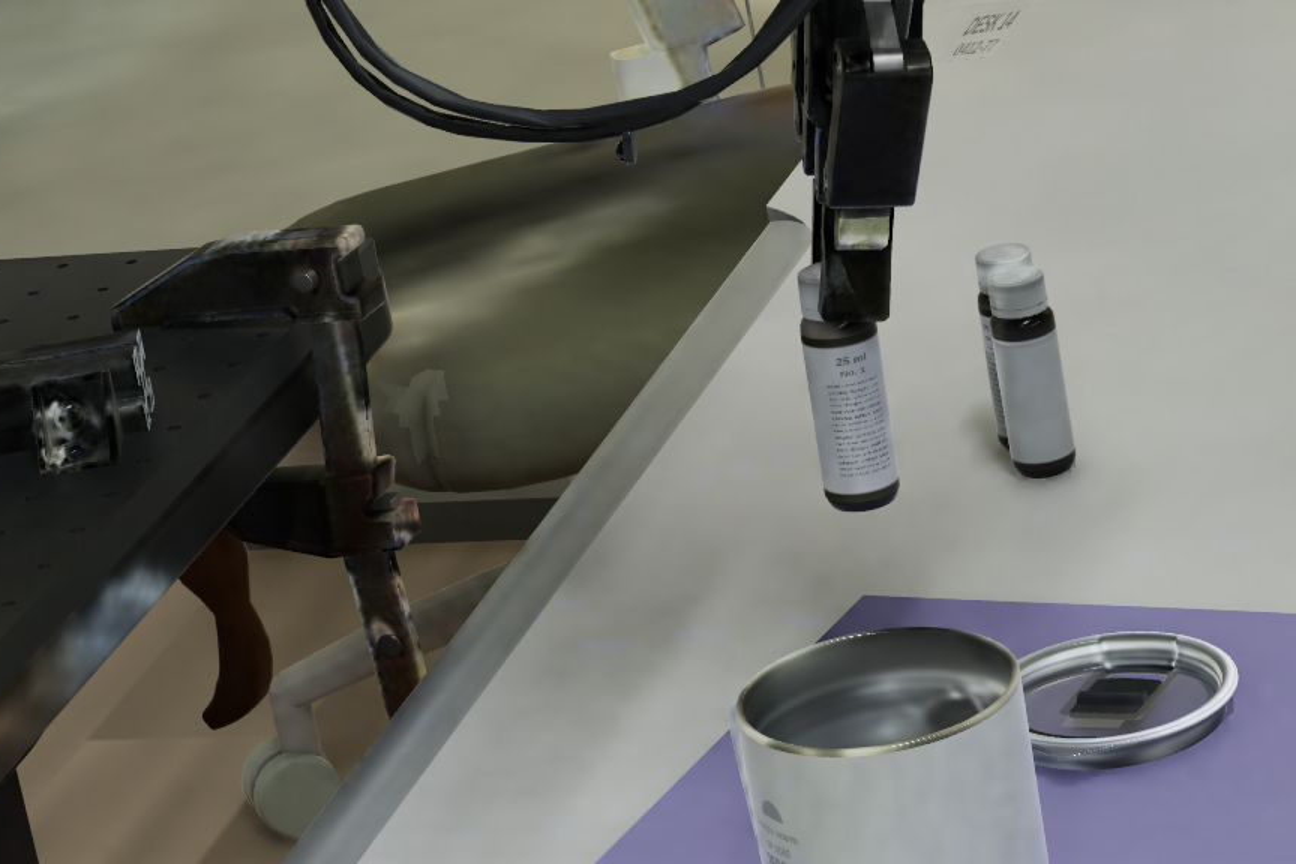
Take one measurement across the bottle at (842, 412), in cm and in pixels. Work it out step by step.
Real size ≈ 2.4 cm
Opposite edges: (813, 417), (889, 406)
Size in the image = sqrt((889 - 813)^2 + (417 - 406)^2) = 77 px
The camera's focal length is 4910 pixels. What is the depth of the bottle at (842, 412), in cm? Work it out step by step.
Distance = focal length * real size / size in the image = 4910 * 2.4 / 77 = 153.0 cm
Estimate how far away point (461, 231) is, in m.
3.272
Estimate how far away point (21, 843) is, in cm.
169.8
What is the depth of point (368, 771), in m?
1.694
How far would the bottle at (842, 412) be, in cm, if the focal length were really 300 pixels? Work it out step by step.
Distance = focal length * real size / size in the image = 300 * 2.4 / 77 = 9.4 cm
